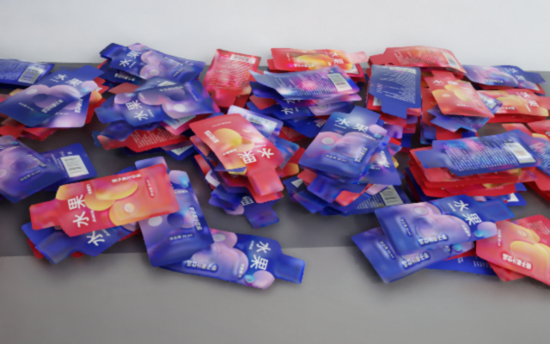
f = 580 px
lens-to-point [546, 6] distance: 90.0 centimetres
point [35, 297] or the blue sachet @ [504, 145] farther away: the blue sachet @ [504, 145]
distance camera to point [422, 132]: 73.4 centimetres
